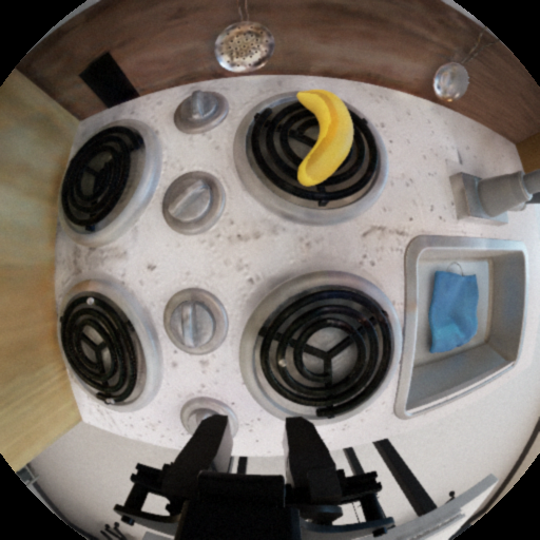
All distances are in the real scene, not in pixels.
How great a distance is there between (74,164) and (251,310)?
238 mm

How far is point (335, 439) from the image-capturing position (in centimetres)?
16.6

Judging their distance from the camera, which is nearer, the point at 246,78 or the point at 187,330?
the point at 187,330

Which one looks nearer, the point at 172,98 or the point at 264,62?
the point at 264,62

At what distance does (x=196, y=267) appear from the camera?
6.61 inches

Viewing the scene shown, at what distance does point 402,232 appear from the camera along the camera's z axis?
0.555ft

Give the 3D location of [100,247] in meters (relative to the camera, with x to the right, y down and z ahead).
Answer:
(-0.158, -0.021, 0.168)

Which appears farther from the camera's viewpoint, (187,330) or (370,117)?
(370,117)

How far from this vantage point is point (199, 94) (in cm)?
15.0

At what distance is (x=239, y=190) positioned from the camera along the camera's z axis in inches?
6.65

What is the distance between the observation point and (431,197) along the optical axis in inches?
6.69

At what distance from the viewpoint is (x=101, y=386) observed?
14.8 cm

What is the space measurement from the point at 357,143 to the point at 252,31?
13.4 centimetres

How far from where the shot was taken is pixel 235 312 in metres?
0.168

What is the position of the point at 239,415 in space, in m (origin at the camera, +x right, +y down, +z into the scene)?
(-0.026, 0.126, 0.166)

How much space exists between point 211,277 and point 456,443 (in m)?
1.763

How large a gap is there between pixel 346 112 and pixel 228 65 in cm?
11.2
